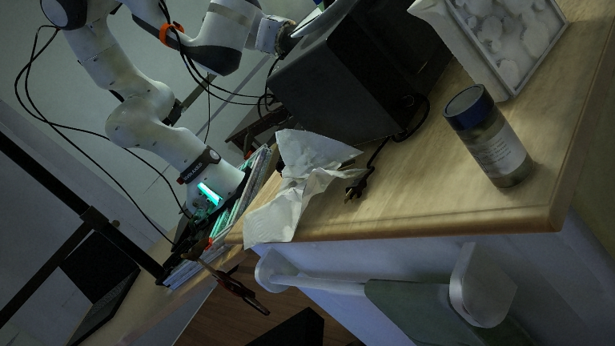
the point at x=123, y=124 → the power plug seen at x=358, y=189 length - 74.3 centimetres.
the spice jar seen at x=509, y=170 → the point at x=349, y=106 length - 32.7 centimetres.
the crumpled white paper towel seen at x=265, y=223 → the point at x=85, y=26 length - 71.5 centimetres.
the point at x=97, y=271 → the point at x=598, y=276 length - 177.9 centimetres.
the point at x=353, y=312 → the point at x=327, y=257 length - 26.5 centimetres.
